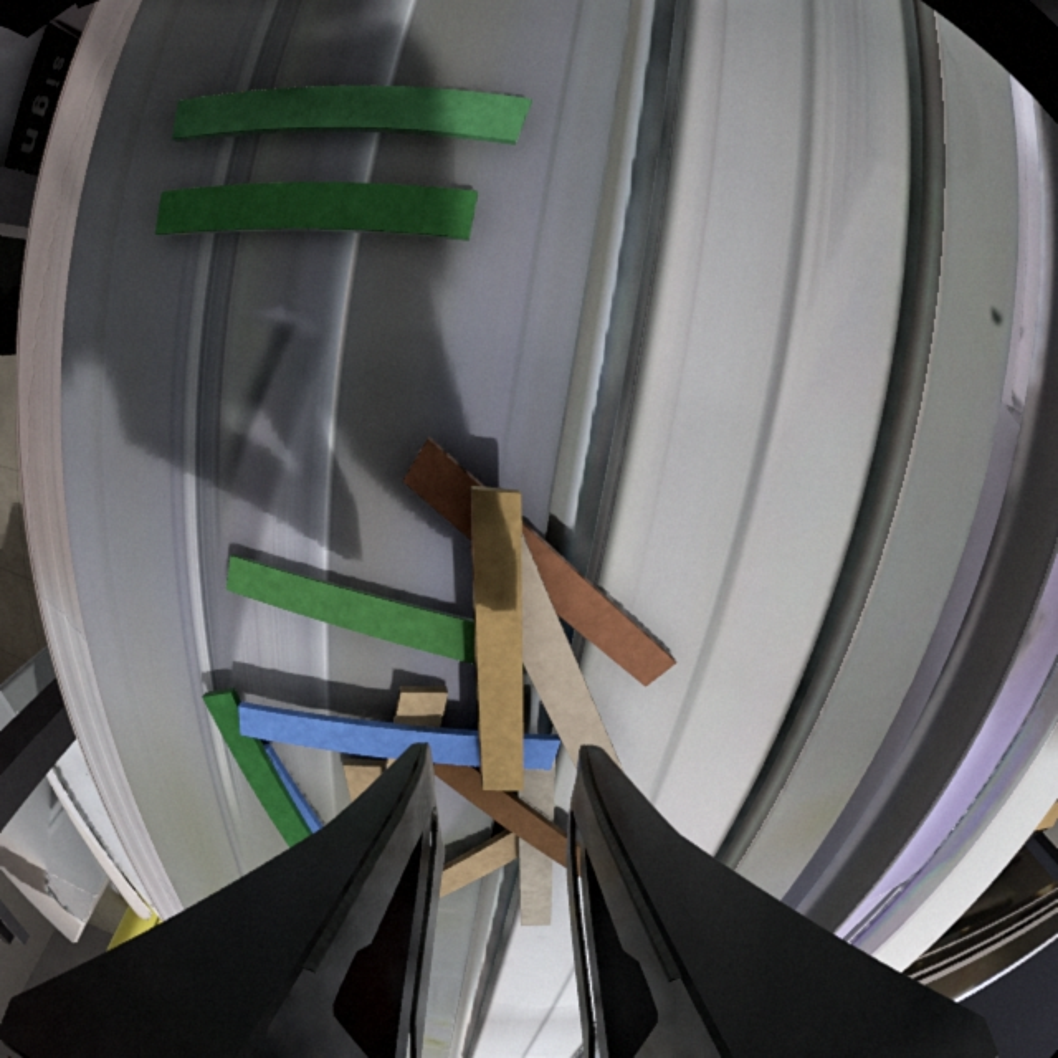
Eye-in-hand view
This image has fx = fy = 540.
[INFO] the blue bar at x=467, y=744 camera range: 5 in
